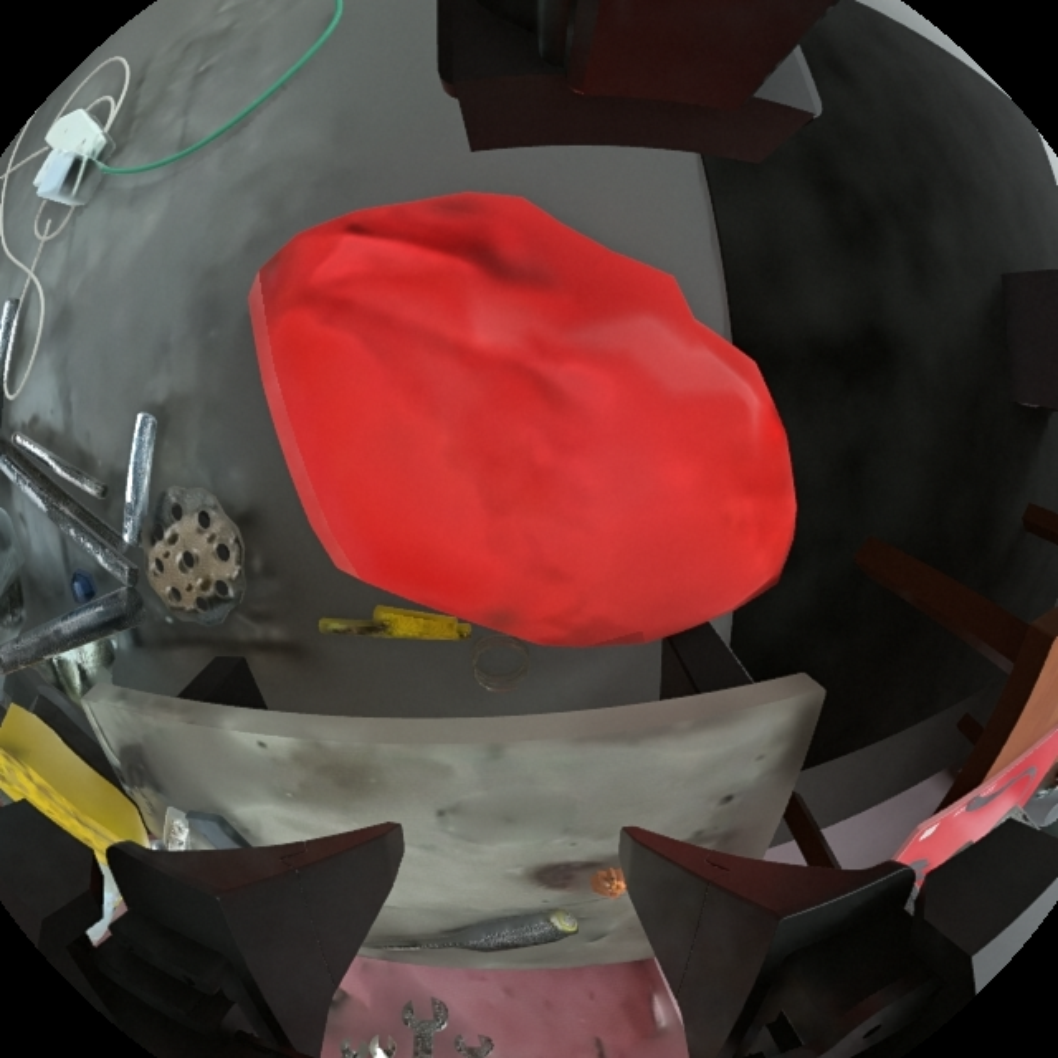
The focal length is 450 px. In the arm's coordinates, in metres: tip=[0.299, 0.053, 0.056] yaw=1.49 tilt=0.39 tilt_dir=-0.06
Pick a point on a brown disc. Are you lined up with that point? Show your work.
Brown disc: at (199, 559)
Where the gripper would land: (517, 610)
Gap right in the image ≈ -0.260 m
Gap up in the image ≈ 0.002 m
Image right, in the arm's axes = (cos(yaw), sin(yaw)) = (cos(1.49), sin(1.49)) = (0.081, 0.997)
Image up, in the arm's axes = (-sin(yaw), cos(yaw)) = (-0.997, 0.081)
Move = gap right × image right + gap up × image up = -0.260 × (0.081, 0.997) + 0.002 × (-0.997, 0.081) = (-0.023, -0.259) m
Target = tip + move = (0.299, 0.053) + (-0.023, -0.259) = (0.276, -0.206) m
Length of the move = √((-0.023)² + (-0.259)²) = 0.260 m
Lined up (within 0.02 m)? 0.260 ≥ 0.02, so no
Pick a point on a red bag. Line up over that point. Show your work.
Red bag: at (505, 362)
Where the gripper would land: (517, 610)
Gap right in the image ≈ -0.005 m
Gap up in the image ≈ 0.127 m
Image right, in the arm's axes = (cos(yaw), sin(yaw)) = (cos(1.49), sin(1.49)) = (0.081, 0.997)
Image up, in the arm's axes = (-sin(yaw), cos(yaw)) = (-0.997, 0.081)
Move = gap right × image right + gap up × image up = -0.005 × (0.081, 0.997) + 0.127 × (-0.997, 0.081) = (-0.127, 0.005) m
Target = tip + move = (0.299, 0.053) + (-0.127, 0.005) = (0.172, 0.058) m
Length of the move = √((-0.127)² + 0.005²) = 0.127 m
Lined up already (within 0.02 m)? 0.127 ≥ 0.02, so no
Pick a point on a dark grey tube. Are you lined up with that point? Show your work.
Dark grey tube: at (91, 615)
Where the gripper would land: (517, 610)
Gap right in the image ≈ -0.379 m
Gap up in the image ≈ -0.037 m
Image right, in the arm's axes = (cos(yaw), sin(yaw)) = (cos(1.49), sin(1.49)) = (0.081, 0.997)
Image up, in the arm's axes = (-sin(yaw), cos(yaw)) = (-0.997, 0.081)
Move = gap right × image right + gap up × image up = -0.379 × (0.081, 0.997) + (-0.037) × (-0.997, 0.081) = (0.006, -0.381) m
Target = tip + move = (0.299, 0.053) + (0.006, -0.381) = (0.305, -0.328) m
Length of the move = √(0.006² + (-0.381)²) = 0.381 m
Lined up (within 0.02 m)? 0.381 ≥ 0.02, so no
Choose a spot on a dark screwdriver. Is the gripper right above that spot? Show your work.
Dark screwdriver: at (505, 929)
Where the gripper would land: (517, 610)
Gap right in the image ≈ -0.013 m
Gap up in the image ≈ -0.257 m
Image right, in the arm's axes = (cos(yaw), sin(yaw)) = (cos(1.49), sin(1.49)) = (0.081, 0.997)
Image up, in the arm's axes = (-sin(yaw), cos(yaw)) = (-0.997, 0.081)
Move = gap right × image right + gap up × image up = -0.013 × (0.081, 0.997) + (-0.257) × (-0.997, 0.081) = (0.255, -0.034) m
Target = tip + move = (0.299, 0.053) + (0.255, -0.034) = (0.554, 0.019) m
Length of the move = √(0.255² + (-0.034)²) = 0.257 m
Lined up (within 0.02 m)? 0.257 ≥ 0.02, so no
